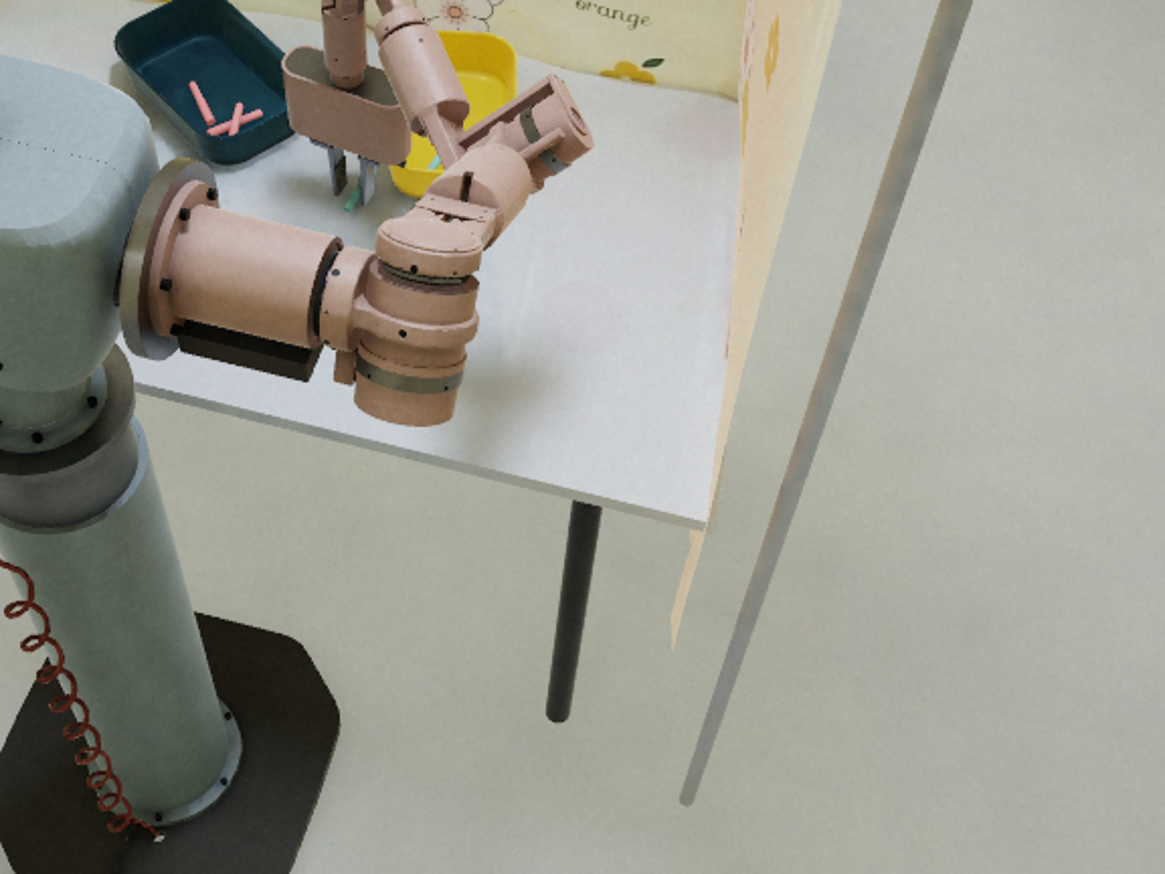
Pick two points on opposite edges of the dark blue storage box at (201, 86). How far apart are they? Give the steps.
Actual size ≈ 16.6 cm
Edges: (167, 121), (258, 29)
Size in the image = sqrt((258 - 167)^2 + (121 - 29)^2) = 129 px
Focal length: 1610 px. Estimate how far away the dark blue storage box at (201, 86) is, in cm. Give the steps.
Depth = focal length * actual size / size in the image = 1610 * 16.6 / 129 = 207.2 cm
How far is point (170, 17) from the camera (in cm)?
205.3
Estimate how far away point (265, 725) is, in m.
2.319
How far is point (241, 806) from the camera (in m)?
2.250
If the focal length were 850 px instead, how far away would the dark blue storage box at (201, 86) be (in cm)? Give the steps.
Depth = focal length * actual size / size in the image = 850 * 16.6 / 129 = 109.4 cm
